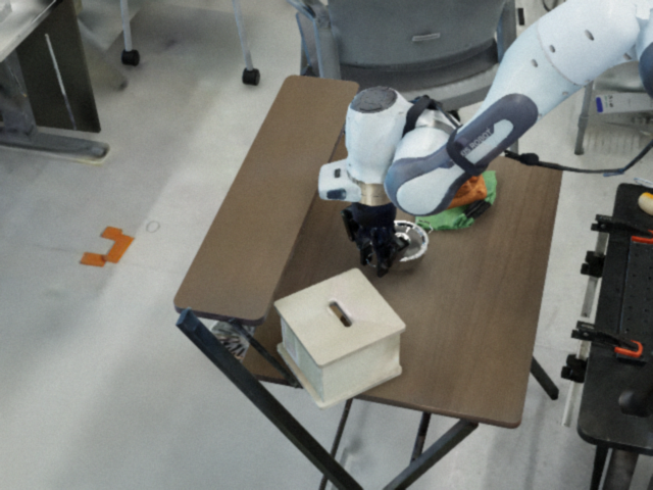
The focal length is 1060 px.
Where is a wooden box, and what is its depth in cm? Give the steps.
Position in the image: (321, 347)
Edges: (316, 284), (366, 390)
Apparent span = √((366 − 316)² + (390 − 284)²) = 117 px
Physical span ≈ 18.2 cm
Depth = focal length × physical span / apparent span = 1060 × 18.2 / 117 = 164.9 cm
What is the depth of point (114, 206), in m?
3.049
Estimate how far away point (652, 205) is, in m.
1.896
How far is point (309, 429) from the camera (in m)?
2.466
